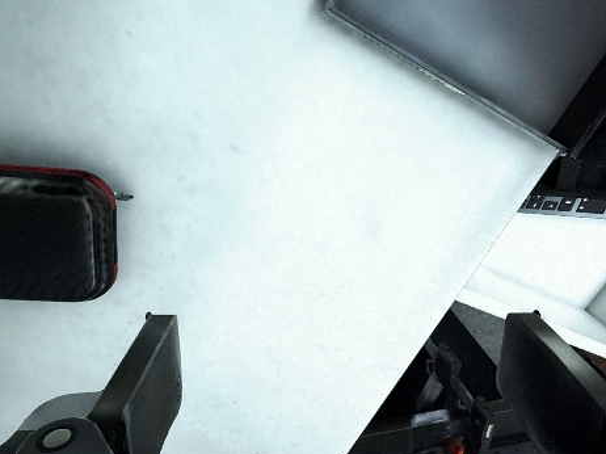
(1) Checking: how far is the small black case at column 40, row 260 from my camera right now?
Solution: 0.217 meters.
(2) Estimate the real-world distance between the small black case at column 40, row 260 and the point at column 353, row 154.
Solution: 0.174 meters.
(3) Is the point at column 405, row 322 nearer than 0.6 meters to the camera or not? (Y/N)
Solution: Y.
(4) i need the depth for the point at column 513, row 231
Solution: 0.490 meters.
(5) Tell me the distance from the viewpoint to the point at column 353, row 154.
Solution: 0.256 meters.
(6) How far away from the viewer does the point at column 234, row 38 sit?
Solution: 0.221 meters.
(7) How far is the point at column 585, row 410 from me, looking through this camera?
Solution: 0.084 meters.
